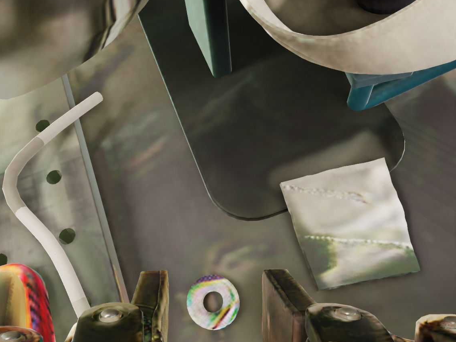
| gripper line-up move for the small packet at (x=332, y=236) | right by 4.3 cm, up by 1.3 cm |
| required vertical TCP shift to the spot at (x=174, y=84), wrist frame | up by 7.3 cm |
| the washer approach-axis distance ahead of gripper | 2.7 cm |
| the spot at (x=242, y=187) vertical displacement from gripper boresight, wrist camera | up by 2.9 cm |
| the spot at (x=58, y=119) in-plane fingertip correction | left by 6.1 cm, up by 5.6 cm |
| measured depth of the small packet | 16.3 cm |
| required lateral move for the spot at (x=174, y=84) | left |
